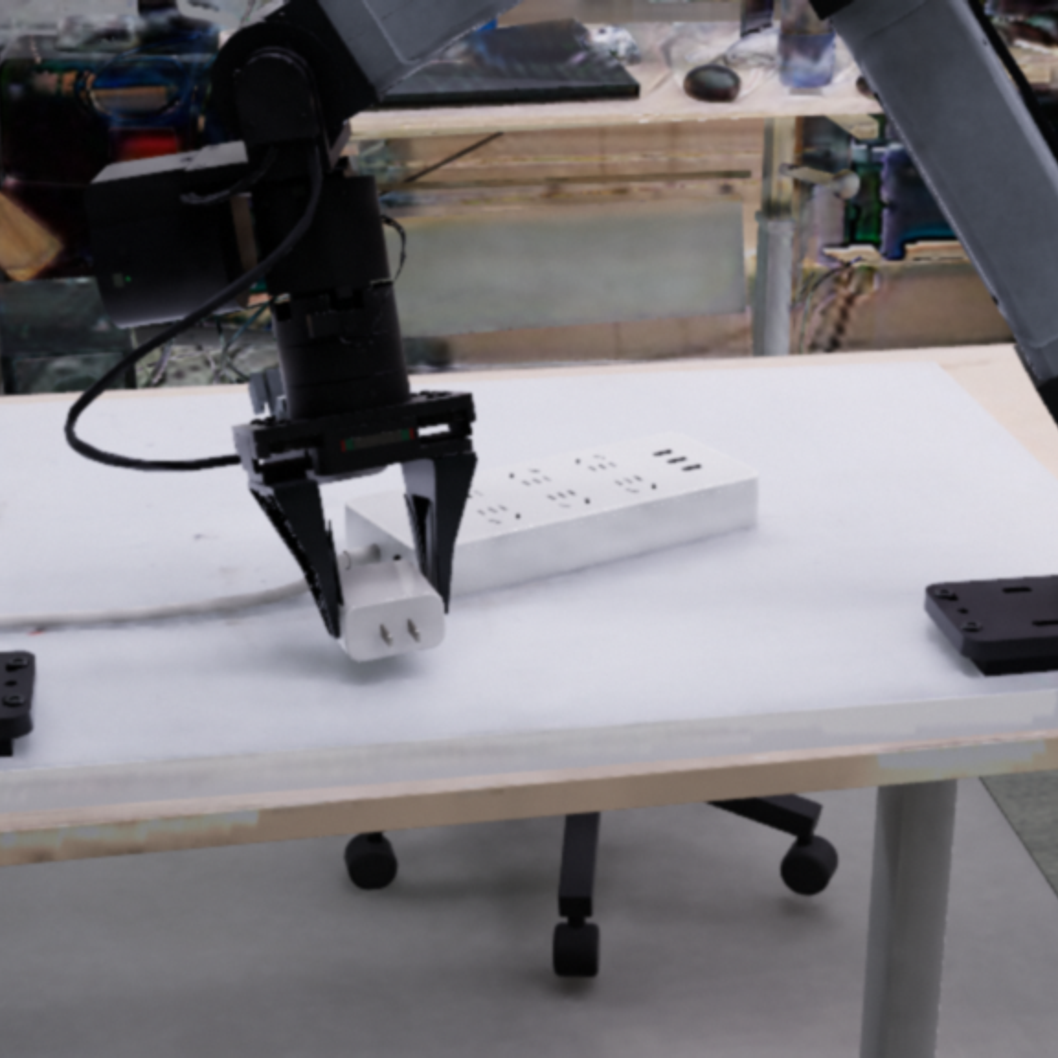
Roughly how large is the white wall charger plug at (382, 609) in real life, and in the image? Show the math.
True span ≈ 4.8 cm
Edge pixels: (339, 617), (442, 599)
Span in the image = √((442 − 339)² + (617 − 599)²) = 105 px
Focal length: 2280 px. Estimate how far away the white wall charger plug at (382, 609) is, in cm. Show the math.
Distance = focal length × true span ÷ span in the image = 2280 × 4.8 ÷ 105 = 104.2 cm
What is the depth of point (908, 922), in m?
1.546
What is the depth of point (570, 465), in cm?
124.1
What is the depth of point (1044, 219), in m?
1.012
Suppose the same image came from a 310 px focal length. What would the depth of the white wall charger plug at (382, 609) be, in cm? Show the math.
Distance = focal length × true span ÷ span in the image = 310 × 4.8 ÷ 105 = 14.2 cm
